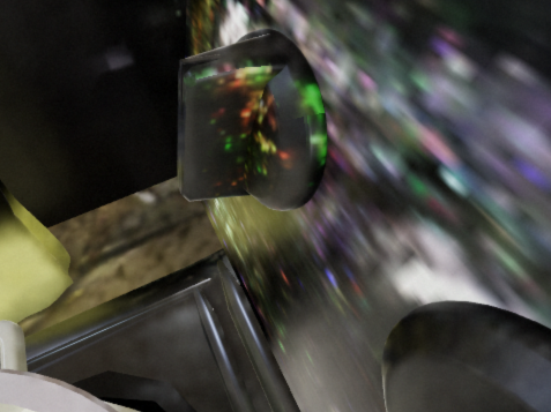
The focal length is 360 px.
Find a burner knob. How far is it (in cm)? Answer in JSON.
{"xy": [266, 99], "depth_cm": 7.3}
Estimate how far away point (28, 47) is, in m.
0.258
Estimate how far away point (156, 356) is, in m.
0.270
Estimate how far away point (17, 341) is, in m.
0.189
